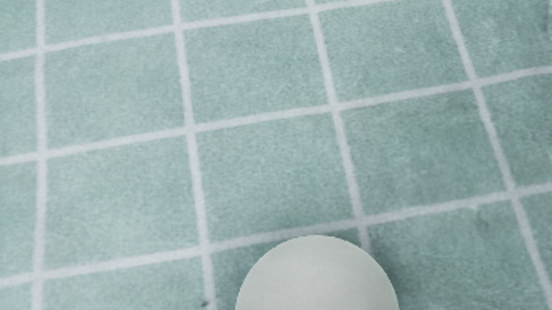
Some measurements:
pixel (279,189) distance from viewpoint - 16 centimetres
range to pixel (87,208) - 16 centimetres
pixel (540,32) distance from pixel (63,282) - 17 centimetres
distance from pixel (279,189) to pixel (543,198) - 8 centimetres
deeper object, pixel (63,282) vs pixel (271,74) - Pixel (271,74)
depth at pixel (498,61) - 17 centimetres
proximity winner pixel (543,198) vs pixel (540,32) - Pixel (543,198)
straight-line distance pixel (87,208) to pixel (498,61) - 14 centimetres
